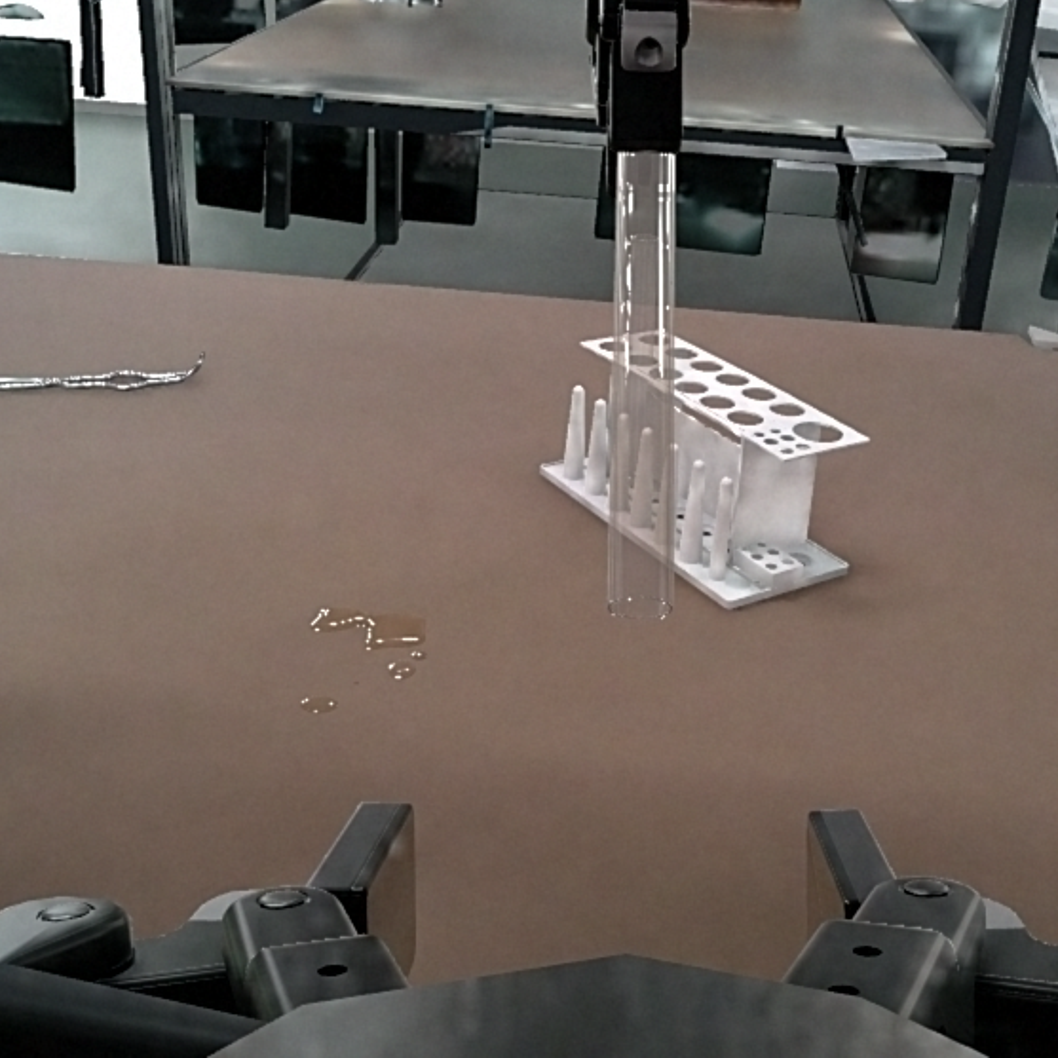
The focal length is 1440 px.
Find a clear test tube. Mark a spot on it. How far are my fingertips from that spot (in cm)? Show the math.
Where the fingertips would meet: at (611, 872), depth ≈ 19.6 cm
Clear test tube: at (641, 209), depth ≈ 42.8 cm
Forward = object depth − fingertip depth = 42.8 − 19.6 = 23.2 cm
Right of the fingertips ≈ 0.7 cm
Down from the fingertips ≈ -13.8 cm
Straight-line distance = √(forward² + right² + down²) = √(23.2² + 0.7² + (-13.8)²) = 27.0 cm
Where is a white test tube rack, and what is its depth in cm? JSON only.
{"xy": [775, 508], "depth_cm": 93.1}
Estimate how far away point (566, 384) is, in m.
1.206
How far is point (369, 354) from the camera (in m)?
1.241
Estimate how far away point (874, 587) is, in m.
0.921
